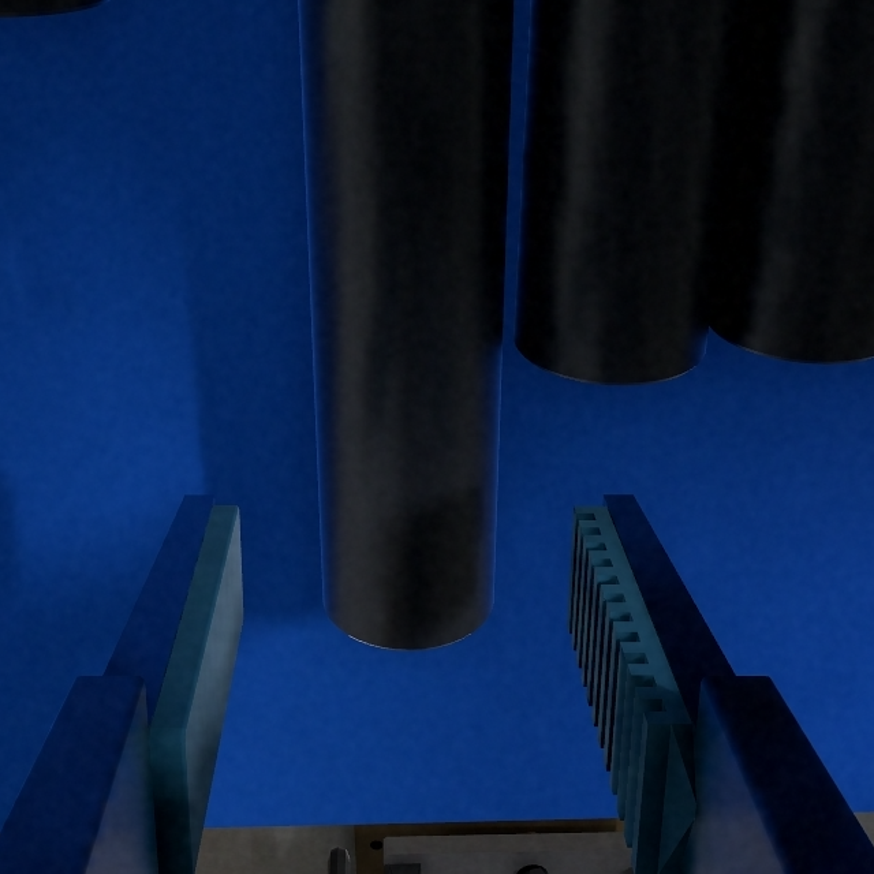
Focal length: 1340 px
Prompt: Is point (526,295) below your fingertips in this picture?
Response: No.

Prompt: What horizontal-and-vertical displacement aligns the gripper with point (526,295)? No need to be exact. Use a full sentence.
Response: To aim the arm at point (526,295), jog it 1 inch right and 1 inch up.

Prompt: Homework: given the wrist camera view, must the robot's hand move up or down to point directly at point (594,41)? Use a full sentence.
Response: Going by the hand-eye camera, the hand must shift toward point (594,41) up.

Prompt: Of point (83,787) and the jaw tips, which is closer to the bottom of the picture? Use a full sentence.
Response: Point (83,787) is closer to the bottom edge than the jaw tips.

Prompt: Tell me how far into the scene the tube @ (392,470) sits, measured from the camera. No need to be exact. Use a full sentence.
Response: Seen from the camera, the tube @ (392,470) lies at a depth of 7 inches.

